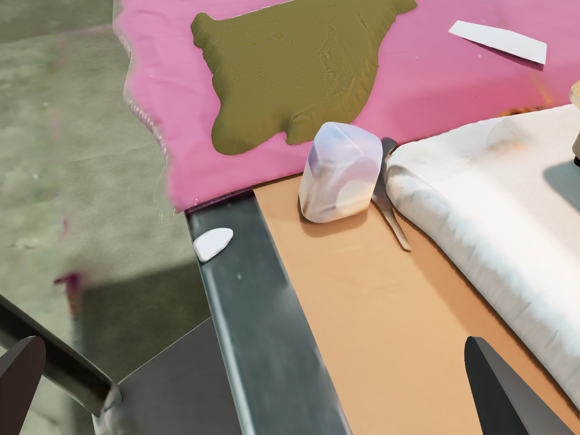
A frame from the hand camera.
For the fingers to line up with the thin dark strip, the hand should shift eight centimetres right.
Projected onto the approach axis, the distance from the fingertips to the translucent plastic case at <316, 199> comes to twenty-five centimetres.
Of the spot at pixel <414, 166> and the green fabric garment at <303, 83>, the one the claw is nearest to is the spot at pixel <414, 166>.
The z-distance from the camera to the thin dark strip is thirty-nine centimetres.
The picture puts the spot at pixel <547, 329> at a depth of twenty-nine centimetres.
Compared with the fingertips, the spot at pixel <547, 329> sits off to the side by fifteen centimetres right.
